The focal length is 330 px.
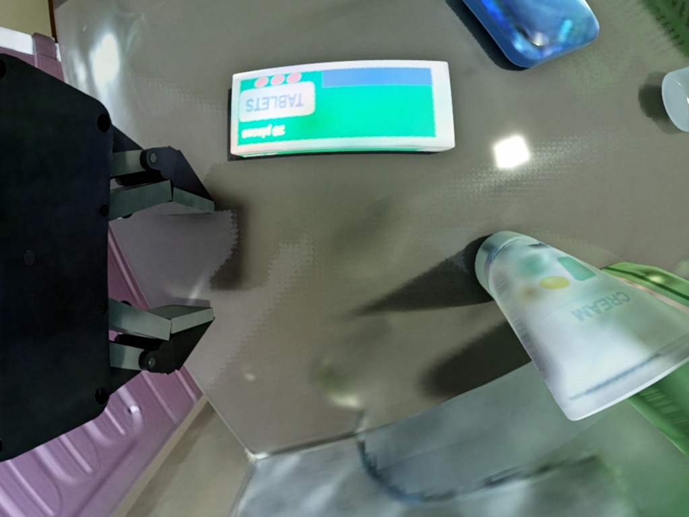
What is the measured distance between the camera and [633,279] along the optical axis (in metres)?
0.12

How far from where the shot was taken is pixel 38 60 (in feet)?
0.61

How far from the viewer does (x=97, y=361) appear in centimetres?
6.2

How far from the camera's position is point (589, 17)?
103mm

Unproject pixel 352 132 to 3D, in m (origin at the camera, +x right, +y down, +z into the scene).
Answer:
(0.003, -0.055, 0.136)

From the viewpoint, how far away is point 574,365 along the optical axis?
6.3 cm

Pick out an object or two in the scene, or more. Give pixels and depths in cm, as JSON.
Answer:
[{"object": "cream tube", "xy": [609, 329], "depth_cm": 6.7}]

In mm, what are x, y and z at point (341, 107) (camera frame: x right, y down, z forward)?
(-1, -66, 134)

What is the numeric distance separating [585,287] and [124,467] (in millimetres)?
274

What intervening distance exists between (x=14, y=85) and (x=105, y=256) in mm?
47

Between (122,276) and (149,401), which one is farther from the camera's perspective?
(122,276)

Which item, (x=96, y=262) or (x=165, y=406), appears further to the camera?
(x=165, y=406)

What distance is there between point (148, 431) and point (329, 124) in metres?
0.24

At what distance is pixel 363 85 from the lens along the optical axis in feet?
0.43

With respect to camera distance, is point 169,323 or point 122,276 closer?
point 169,323

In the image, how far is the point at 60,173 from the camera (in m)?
0.05

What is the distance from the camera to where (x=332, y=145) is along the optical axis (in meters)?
0.14
